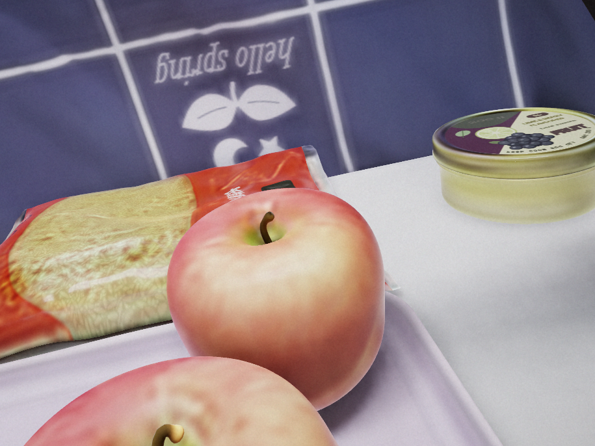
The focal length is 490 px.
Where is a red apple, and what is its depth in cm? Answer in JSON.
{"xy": [296, 292], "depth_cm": 14.7}
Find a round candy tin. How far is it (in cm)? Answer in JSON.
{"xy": [502, 207], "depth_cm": 28.1}
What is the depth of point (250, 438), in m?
0.098
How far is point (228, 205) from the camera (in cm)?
19.6
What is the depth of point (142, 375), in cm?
12.0
